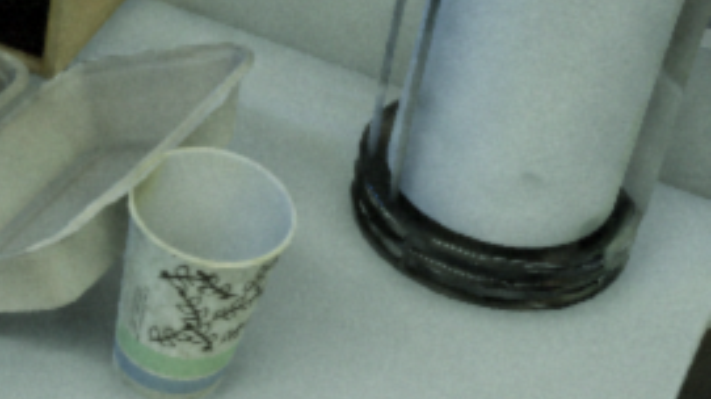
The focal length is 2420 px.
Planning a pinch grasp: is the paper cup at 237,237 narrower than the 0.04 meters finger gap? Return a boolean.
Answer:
False
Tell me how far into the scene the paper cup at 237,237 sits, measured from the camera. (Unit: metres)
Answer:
Approx. 1.29 meters
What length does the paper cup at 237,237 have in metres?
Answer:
Approx. 0.14 meters
